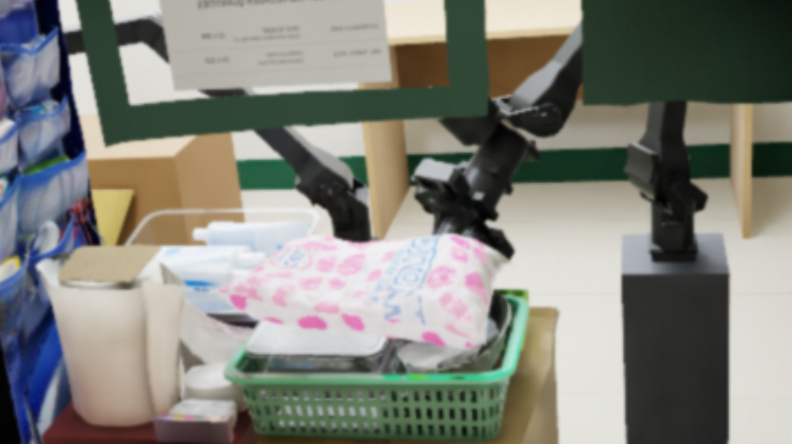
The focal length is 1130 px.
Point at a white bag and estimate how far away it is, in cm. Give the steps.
Location: (120, 388)
Opposite edges: (59, 340), (180, 338)
Size in the image = sqrt((180 - 59)^2 + (340 - 338)^2) = 121 px
Real size: about 14.3 cm
Depth = focal length * real size / size in the image = 1130 * 14.3 / 121 = 133.5 cm
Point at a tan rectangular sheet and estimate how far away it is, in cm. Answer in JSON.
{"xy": [100, 271], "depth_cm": 127.8}
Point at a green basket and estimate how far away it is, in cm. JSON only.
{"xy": [232, 369], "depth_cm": 123.0}
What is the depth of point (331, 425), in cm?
122.6
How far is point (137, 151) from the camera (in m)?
2.60
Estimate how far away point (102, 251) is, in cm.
133.1
